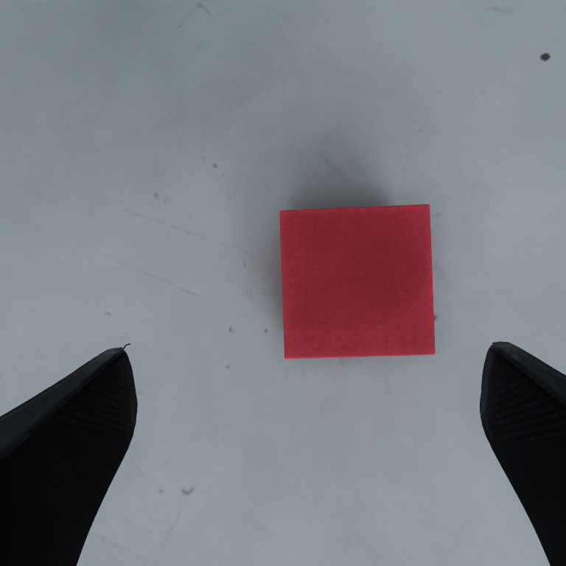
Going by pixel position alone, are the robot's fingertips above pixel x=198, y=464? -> Yes.
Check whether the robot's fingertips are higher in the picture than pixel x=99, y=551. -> Yes.
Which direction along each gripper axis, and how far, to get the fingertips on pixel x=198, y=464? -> Shift 0.045 m to the left, 0.085 m down and 0.056 m forward.
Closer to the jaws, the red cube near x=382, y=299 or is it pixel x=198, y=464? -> Nearer: the red cube near x=382, y=299
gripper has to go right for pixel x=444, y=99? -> Yes
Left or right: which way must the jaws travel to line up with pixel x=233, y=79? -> Confirmed: left.
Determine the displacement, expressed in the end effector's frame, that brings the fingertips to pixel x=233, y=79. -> The TCP reaches pixel x=233, y=79 after a tool-frame translation of 0.032 m to the left, 0.072 m up and 0.127 m forward.
